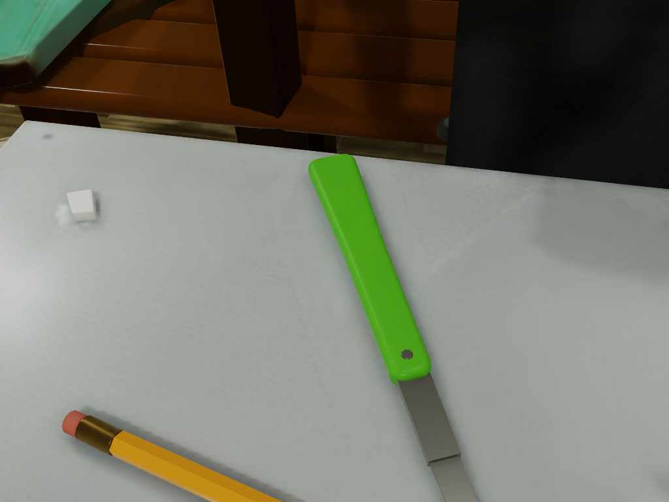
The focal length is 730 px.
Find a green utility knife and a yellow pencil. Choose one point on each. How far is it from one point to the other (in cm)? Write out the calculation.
Green utility knife: at (404, 337), depth ~ 23.9 cm
Yellow pencil: at (74, 420), depth ~ 22.3 cm
Offset across the image ~ 10.5 cm
Depth offset = 23.9 - 22.3 = 1.6 cm
Distance = sqrt(offset across the image**2 + depth offset**2) = sqrt(10.5**2 + 1.6**2) = 10.6 cm
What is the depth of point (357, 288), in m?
0.258
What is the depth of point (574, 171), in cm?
38.5
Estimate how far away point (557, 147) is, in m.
0.379
